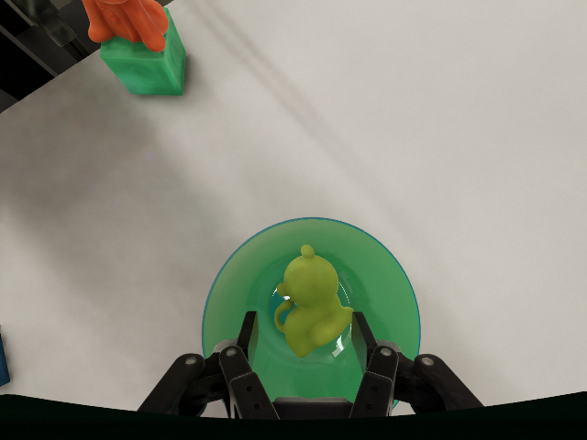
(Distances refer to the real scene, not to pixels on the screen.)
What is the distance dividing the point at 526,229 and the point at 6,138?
551 mm

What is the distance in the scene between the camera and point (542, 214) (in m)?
0.299

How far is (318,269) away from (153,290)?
160 mm

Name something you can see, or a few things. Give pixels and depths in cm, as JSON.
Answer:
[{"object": "yellow animal figurine", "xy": [309, 324], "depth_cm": 23.4}, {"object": "green cube", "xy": [130, 65], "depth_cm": 24.6}]

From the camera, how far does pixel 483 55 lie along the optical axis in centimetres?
32.6

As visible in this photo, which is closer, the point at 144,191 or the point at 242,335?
the point at 242,335

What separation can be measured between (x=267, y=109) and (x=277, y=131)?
1.09 inches

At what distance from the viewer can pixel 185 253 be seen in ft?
0.873

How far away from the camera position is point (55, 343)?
24.6cm

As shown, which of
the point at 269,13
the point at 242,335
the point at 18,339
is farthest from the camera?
the point at 269,13

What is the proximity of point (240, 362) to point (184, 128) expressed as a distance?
245 millimetres

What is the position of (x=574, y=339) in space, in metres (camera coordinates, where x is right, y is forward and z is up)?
(0.292, 0.280, -0.124)

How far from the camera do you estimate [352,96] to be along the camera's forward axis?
1.000 ft

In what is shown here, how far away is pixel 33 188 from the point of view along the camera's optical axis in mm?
265

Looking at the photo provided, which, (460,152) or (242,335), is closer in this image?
(242,335)

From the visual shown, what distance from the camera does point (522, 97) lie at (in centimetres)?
32.0

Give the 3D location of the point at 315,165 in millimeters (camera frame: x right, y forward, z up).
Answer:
(24, 289, 59)

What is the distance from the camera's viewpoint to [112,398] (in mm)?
242
